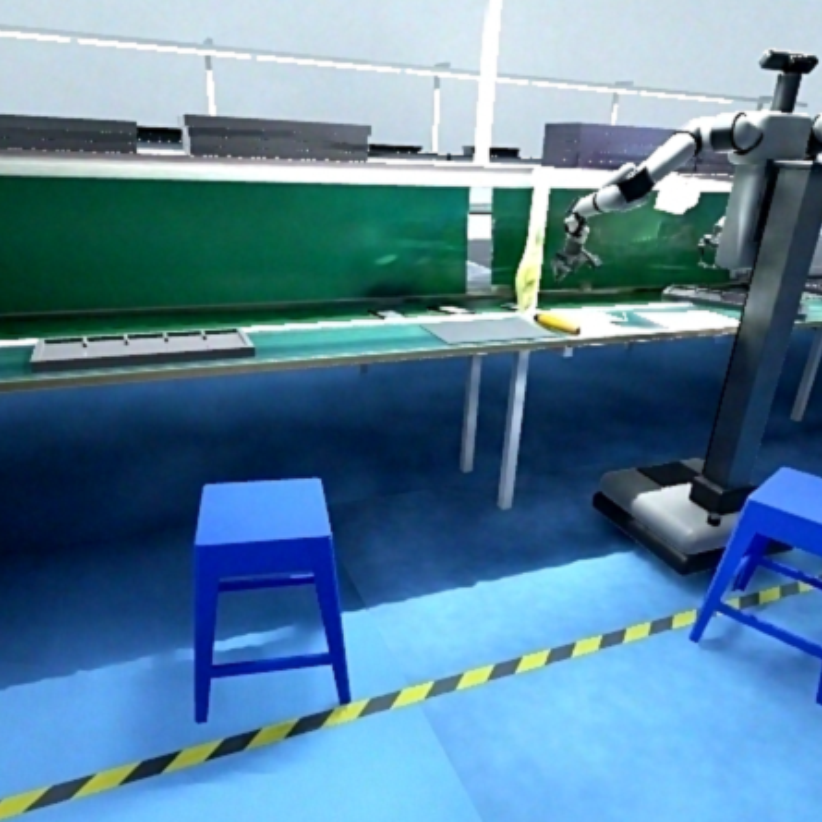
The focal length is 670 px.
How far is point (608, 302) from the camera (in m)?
2.578
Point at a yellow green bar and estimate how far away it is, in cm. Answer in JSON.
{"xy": [534, 241], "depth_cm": 212.3}
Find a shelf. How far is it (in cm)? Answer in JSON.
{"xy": [176, 163], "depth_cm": 169.0}
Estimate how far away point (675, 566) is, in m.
2.097
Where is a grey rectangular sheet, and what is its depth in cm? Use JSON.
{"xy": [475, 333], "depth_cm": 197.2}
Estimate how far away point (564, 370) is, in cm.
421.5
